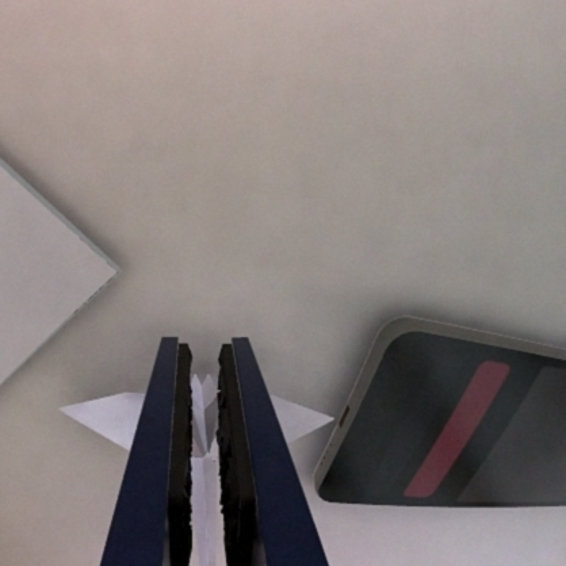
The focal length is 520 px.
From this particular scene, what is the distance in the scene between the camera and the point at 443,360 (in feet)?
0.49

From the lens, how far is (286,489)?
0.203 ft

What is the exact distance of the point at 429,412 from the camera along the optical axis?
158mm

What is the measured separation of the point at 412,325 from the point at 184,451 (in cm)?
9.0

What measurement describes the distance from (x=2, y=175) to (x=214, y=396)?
0.08 metres

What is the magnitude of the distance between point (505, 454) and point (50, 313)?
16.4 cm

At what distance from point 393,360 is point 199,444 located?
0.06 meters

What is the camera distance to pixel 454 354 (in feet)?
0.49

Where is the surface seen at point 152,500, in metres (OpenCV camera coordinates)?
(-0.015, 0.026, 0.057)

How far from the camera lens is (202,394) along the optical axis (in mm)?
131

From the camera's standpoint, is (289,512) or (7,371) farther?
(7,371)

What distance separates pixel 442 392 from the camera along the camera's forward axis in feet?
0.51

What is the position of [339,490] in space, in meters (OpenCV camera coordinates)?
(0.021, 0.071, 0.170)

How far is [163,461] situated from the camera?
0.215ft

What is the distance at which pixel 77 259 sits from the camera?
123 mm

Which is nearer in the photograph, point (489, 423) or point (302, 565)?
point (302, 565)

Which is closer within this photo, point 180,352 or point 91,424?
point 180,352
